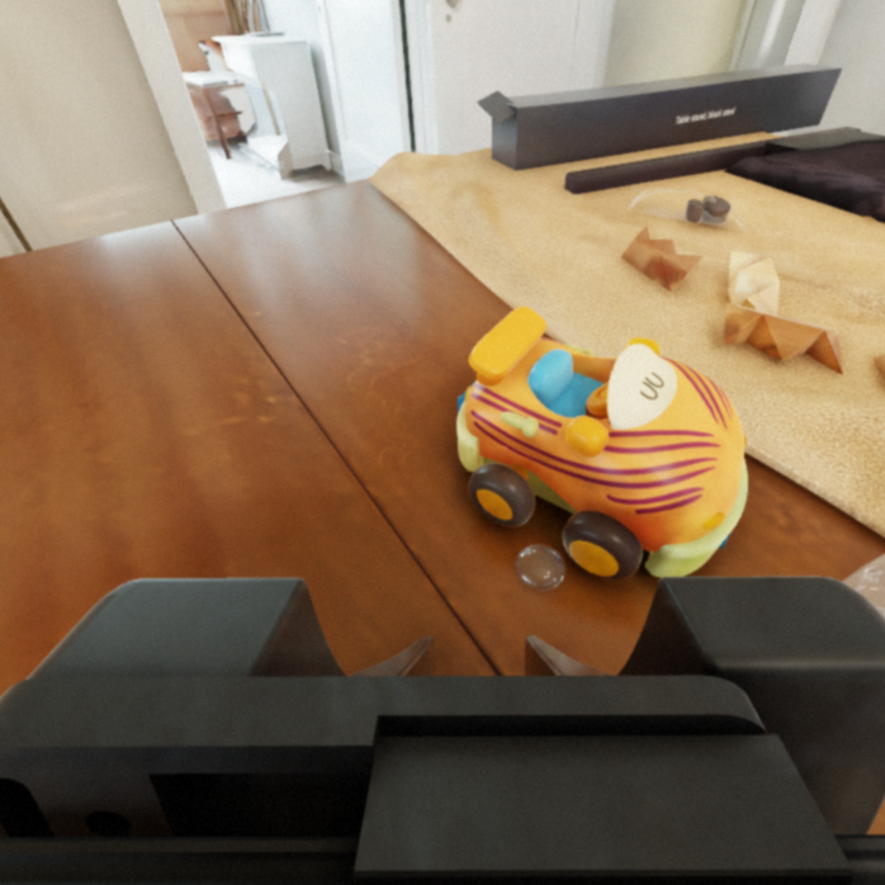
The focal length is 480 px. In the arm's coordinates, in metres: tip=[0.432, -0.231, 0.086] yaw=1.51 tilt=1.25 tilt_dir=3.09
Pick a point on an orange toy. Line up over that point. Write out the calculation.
Orange toy: at (656, 444)
Going straight down, the gripper lands at: (480, 677)
Error right in the picture ≈ 0.060 m
Error up in the picture ≈ 0.053 m
Picture right, in the arm's axes = (cos(yaw), sin(yaw)) = (cos(1.51), sin(1.51)) = (0.061, 0.998)
Picture up, in the arm's axes = (-sin(yaw), cos(yaw)) = (-0.998, 0.061)
Move = error right × picture right + error up × picture up = 0.060 × (0.061, 0.998) + 0.053 × (-0.998, 0.061) = (-0.049, 0.063) m
New position = tip + move = (0.432, -0.231) + (-0.049, 0.063) = (0.383, -0.168) m
Distance to move = √((-0.049)² + 0.063²) = 0.080 m
Lined up before the move (within 0.02 m)? 0.080 ≥ 0.02, so no
